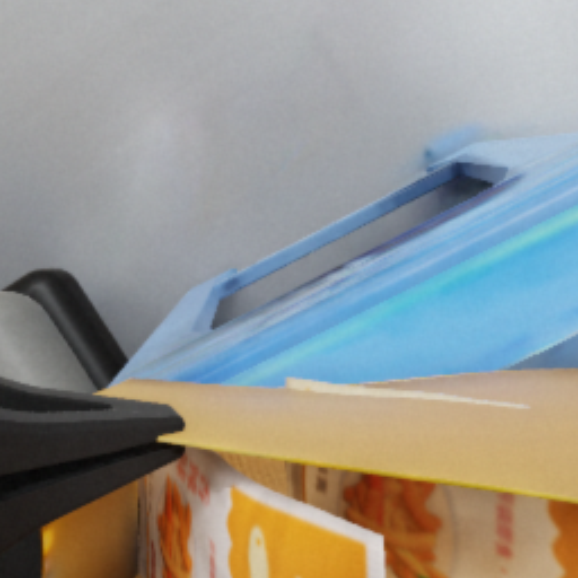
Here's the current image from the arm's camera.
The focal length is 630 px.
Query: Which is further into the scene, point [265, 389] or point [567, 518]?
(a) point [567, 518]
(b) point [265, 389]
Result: b
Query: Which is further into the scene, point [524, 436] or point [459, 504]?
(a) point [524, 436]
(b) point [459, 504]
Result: b
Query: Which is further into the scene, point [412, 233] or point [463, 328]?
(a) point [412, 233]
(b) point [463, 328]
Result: a
